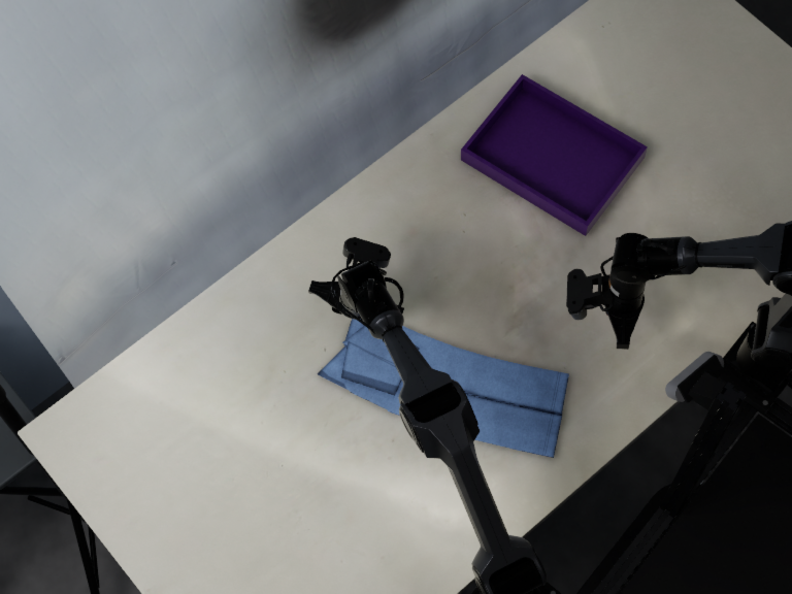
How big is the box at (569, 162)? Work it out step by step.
Physical size ≈ 28.5 cm
Edges: (490, 114), (618, 192)
Size in the image = √((618 − 490)² + (192 − 114)²) = 150 px
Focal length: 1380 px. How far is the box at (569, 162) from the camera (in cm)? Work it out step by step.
Distance from the camera = focal length × physical size ÷ size in the image = 1380 × 28.5 ÷ 150 = 262.2 cm
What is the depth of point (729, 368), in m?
2.365
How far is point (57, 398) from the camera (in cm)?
321.9
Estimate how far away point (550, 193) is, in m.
2.546
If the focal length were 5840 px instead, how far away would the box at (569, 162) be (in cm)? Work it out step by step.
Distance from the camera = focal length × physical size ÷ size in the image = 5840 × 28.5 ÷ 150 = 1109.6 cm
